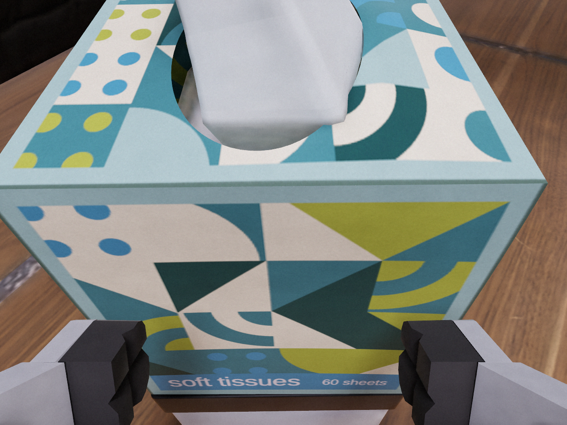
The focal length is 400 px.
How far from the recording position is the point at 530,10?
60.1 centimetres

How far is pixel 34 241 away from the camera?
0.299ft

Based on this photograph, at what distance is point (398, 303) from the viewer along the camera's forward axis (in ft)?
0.38

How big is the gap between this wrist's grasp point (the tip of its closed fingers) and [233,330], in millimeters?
41

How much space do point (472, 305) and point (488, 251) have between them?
22.4 centimetres

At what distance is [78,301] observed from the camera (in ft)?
0.37

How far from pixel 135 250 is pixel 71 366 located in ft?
0.10

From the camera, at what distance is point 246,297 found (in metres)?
0.11

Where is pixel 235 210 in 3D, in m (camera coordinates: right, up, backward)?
(-0.010, 0.000, -0.083)

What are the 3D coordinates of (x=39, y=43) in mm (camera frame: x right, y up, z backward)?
(-317, 220, -526)

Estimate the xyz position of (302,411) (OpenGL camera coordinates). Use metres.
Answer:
(0.009, -0.097, -0.197)

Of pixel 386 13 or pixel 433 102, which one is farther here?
pixel 386 13

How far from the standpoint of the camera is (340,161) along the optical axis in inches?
3.16

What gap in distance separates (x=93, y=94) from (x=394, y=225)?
0.08m

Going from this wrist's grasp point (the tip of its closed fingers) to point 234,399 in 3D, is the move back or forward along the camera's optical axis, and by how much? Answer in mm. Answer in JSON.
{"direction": "forward", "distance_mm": 84}

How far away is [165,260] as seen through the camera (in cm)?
9.8

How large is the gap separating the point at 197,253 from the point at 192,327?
0.138ft

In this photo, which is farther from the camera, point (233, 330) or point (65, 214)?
point (233, 330)

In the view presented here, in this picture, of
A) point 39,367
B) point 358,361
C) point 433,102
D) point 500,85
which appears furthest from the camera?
point 500,85

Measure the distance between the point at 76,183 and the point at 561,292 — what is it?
33.3cm

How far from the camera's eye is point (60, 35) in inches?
21.49

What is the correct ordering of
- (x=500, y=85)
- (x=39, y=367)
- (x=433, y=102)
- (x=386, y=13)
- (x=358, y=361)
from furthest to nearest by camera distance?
(x=500, y=85) → (x=358, y=361) → (x=386, y=13) → (x=433, y=102) → (x=39, y=367)

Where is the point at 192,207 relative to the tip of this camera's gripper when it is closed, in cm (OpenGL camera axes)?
(-1.6, 3.1, 0.9)

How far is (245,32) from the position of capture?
3.07 inches

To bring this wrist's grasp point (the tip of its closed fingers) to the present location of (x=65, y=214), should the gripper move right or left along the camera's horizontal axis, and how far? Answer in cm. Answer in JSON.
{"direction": "left", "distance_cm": 4.3}

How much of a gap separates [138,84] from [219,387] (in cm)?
12.6
